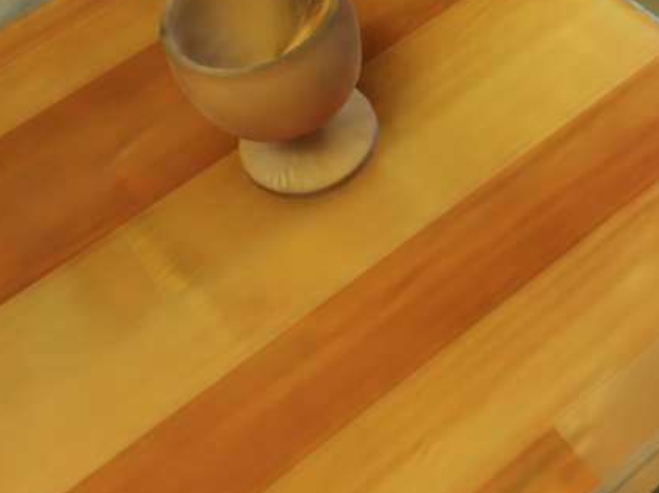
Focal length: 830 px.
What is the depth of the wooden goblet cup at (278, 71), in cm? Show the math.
Physical size ≈ 4.3 cm
Edge pixels: (199, 111), (359, 31)
Size in pixels = √((359 - 199)² + (111 - 31)²) = 179 px
Distance from the camera = focal length · physical size / size in pixels = 830 · 4.3 / 179 = 19.9 cm
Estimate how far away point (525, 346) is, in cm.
19.9
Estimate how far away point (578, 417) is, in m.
0.187
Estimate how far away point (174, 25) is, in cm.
20.4
